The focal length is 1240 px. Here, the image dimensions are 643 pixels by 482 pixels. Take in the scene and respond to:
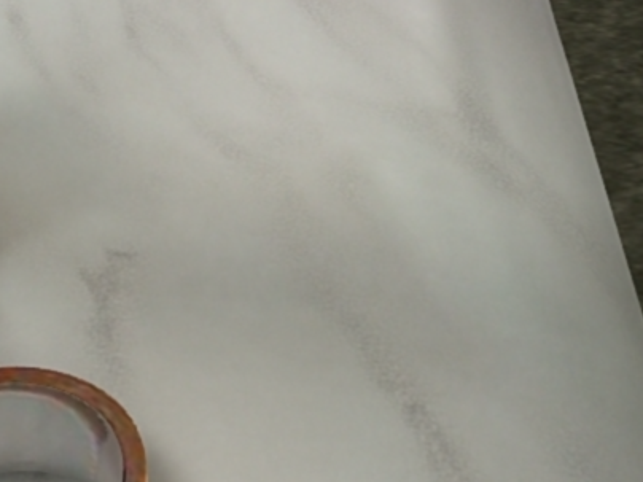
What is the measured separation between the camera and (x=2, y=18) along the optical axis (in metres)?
0.642

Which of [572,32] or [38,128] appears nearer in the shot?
[38,128]

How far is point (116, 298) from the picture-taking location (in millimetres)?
486

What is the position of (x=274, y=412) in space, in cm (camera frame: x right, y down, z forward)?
(-1.7, 6.1, 44.5)

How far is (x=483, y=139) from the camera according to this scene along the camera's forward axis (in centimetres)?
57.0

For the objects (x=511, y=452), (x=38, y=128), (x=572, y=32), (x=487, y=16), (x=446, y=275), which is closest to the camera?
(x=511, y=452)

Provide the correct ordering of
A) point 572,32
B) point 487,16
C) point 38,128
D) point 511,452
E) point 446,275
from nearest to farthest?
point 511,452
point 446,275
point 38,128
point 487,16
point 572,32

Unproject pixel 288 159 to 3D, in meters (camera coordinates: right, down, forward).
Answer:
(-0.015, -0.036, 0.555)

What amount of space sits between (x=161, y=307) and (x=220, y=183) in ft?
0.262

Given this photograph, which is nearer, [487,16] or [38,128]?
[38,128]

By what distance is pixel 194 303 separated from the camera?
485 mm

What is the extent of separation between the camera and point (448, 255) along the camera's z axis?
0.510m

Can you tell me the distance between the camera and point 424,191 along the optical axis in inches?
21.26

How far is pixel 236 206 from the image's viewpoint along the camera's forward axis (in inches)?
20.87

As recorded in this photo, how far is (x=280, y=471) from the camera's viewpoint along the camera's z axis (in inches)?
16.75

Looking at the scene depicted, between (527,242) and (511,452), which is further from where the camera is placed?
(527,242)

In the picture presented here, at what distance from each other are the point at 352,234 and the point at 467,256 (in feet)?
0.155

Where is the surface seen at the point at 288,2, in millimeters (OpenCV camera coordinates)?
(-17, -127, 657)

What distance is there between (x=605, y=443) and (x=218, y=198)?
0.189 m

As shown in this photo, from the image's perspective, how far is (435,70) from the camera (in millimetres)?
610

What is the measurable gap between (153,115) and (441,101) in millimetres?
136

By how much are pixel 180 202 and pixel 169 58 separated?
0.375 feet

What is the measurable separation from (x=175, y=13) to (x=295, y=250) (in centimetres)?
19.6
